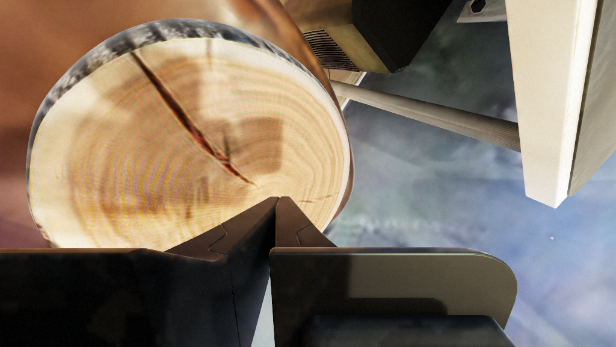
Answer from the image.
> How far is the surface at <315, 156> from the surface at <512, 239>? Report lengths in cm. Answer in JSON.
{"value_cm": 40.6}
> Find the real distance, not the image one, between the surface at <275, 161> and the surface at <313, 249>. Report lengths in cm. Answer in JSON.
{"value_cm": 26.4}
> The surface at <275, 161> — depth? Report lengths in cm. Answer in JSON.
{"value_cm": 28.5}
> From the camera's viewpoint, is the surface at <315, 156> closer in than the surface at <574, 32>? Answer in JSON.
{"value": false}
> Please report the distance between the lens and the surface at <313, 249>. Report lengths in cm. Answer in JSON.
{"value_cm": 2.6}
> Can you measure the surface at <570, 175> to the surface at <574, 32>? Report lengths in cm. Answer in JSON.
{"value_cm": 22.7}
